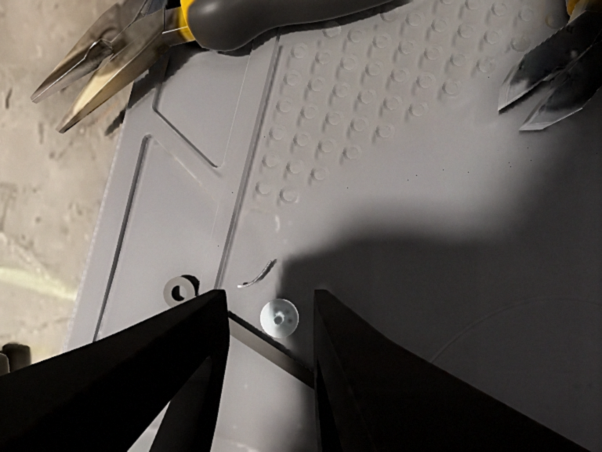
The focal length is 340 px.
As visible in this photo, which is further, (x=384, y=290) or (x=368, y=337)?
(x=384, y=290)

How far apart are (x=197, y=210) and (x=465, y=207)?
0.08 metres

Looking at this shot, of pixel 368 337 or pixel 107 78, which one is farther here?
pixel 107 78

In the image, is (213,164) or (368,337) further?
(213,164)

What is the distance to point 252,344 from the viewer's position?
99 mm

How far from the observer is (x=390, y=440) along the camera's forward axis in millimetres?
22

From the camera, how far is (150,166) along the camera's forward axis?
106mm

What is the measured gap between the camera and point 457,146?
0.10 m

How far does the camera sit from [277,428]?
10.1 centimetres

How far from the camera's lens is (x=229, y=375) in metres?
0.10

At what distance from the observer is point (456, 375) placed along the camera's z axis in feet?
0.32

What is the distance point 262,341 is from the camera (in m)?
0.10

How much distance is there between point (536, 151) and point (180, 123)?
0.349 ft

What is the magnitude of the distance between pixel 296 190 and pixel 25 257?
9.2 cm

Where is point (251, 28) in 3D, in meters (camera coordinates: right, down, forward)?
(-0.014, -0.054, 0.093)

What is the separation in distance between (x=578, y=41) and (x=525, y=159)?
30 mm

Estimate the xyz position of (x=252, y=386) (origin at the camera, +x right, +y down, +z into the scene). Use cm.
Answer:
(-1.5, 4.9, 10.2)
